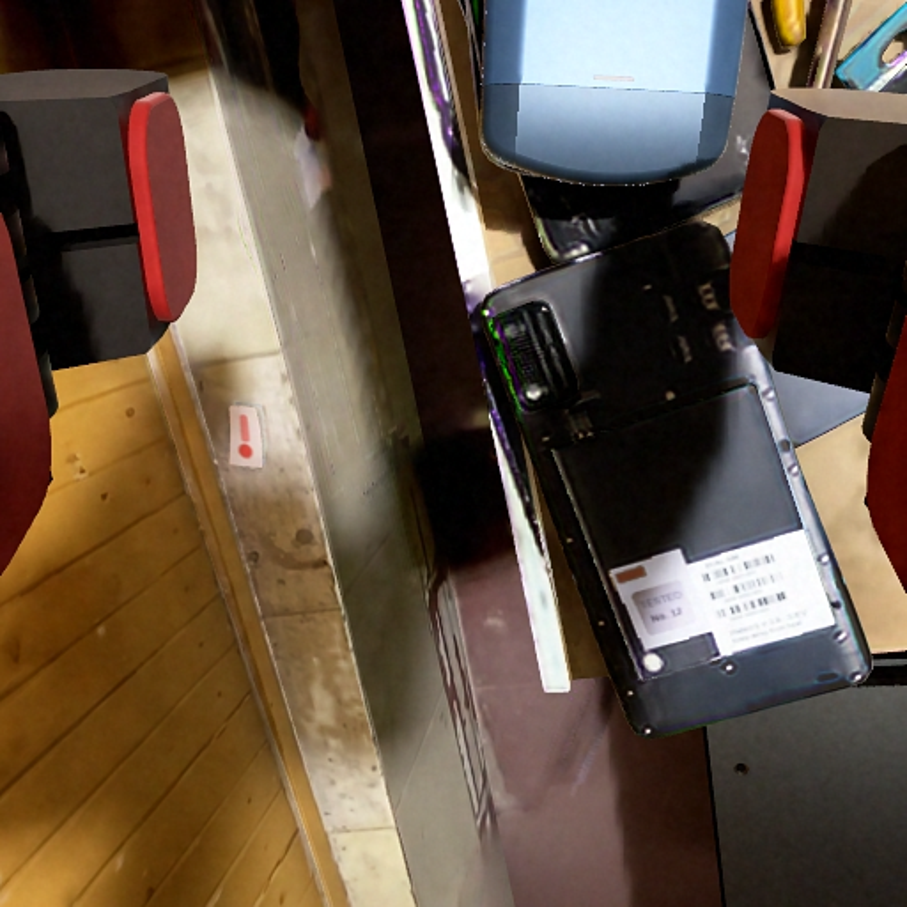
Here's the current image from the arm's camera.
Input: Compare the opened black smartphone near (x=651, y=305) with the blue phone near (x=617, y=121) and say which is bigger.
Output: Looks like the opened black smartphone.
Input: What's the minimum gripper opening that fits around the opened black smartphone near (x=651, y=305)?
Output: Looks like 2.7 in.
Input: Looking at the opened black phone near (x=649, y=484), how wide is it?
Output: 2.3 in, roughly.
